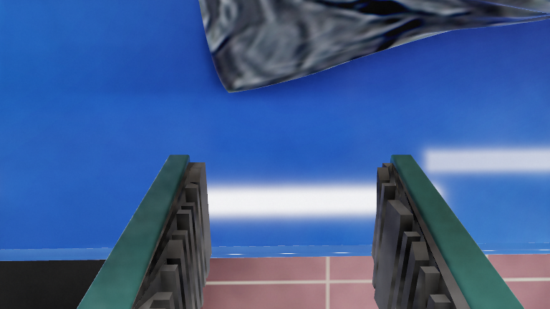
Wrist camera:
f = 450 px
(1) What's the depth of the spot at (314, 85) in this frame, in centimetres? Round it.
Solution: It's 24 centimetres away.
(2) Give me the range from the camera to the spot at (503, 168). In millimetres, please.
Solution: 248 millimetres from the camera.
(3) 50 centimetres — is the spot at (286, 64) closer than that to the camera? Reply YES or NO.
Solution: YES.
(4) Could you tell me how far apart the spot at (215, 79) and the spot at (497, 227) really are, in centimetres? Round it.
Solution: Straight line: 18 centimetres.
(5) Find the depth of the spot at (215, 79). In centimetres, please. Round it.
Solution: It's about 24 centimetres away.
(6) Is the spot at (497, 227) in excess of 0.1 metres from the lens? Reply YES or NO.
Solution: YES.
